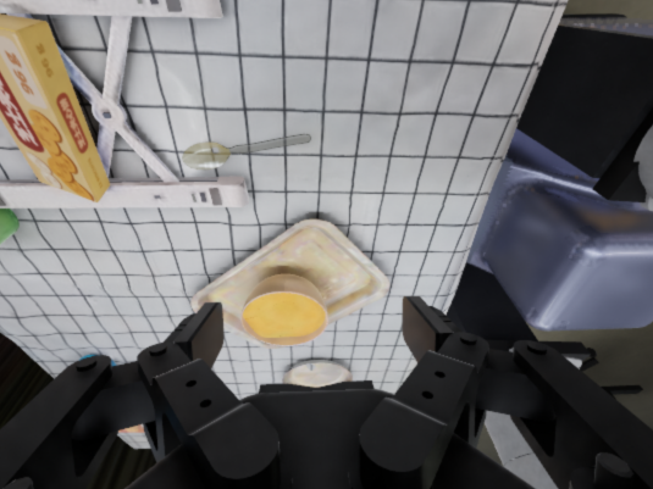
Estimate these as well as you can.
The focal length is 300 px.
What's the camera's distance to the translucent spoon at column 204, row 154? 30.0 centimeters
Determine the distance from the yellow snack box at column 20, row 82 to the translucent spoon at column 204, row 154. 14.6 centimeters
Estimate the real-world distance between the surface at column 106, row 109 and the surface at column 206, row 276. 24.6 centimeters
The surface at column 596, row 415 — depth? 7.6 centimeters
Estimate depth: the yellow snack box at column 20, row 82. 21.1 centimeters
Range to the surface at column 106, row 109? 25.5 centimeters
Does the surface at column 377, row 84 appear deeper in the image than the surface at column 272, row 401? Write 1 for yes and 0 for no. 1
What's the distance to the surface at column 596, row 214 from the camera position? 44.7 centimeters
